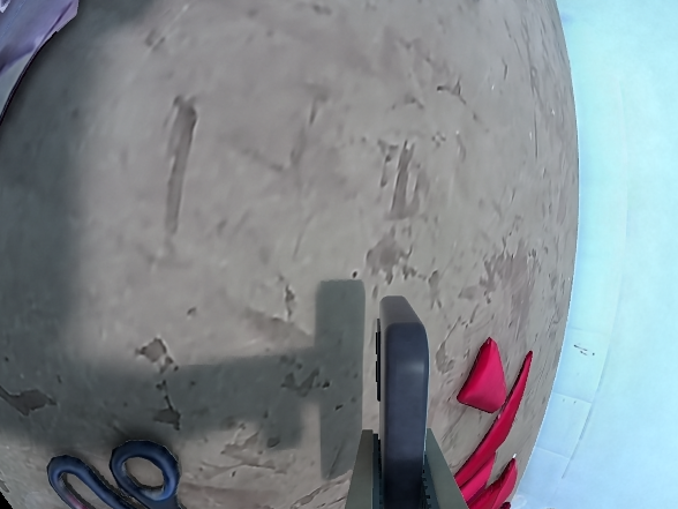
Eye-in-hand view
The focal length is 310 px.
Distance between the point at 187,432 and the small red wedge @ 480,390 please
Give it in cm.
about 33.3 cm

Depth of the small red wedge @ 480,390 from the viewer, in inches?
about 13.5 in

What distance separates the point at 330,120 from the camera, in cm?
about 19.4 cm

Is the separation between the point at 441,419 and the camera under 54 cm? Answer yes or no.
yes

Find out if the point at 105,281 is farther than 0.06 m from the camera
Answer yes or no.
yes

